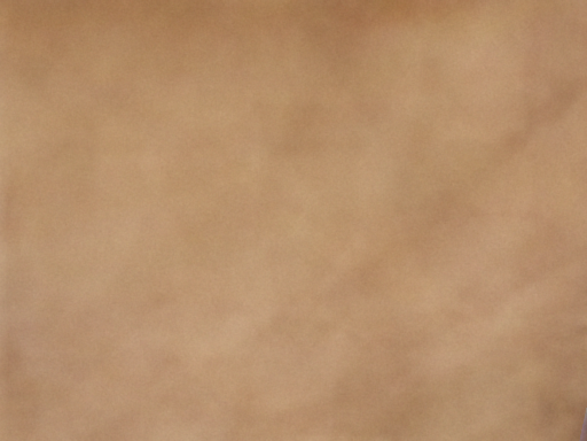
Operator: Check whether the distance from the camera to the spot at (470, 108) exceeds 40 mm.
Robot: Yes
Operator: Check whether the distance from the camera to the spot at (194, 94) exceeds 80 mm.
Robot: No
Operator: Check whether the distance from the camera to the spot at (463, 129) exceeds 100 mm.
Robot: No
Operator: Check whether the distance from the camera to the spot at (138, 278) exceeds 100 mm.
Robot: No
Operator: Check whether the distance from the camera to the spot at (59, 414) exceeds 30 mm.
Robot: Yes
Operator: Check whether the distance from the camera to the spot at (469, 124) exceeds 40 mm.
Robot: Yes
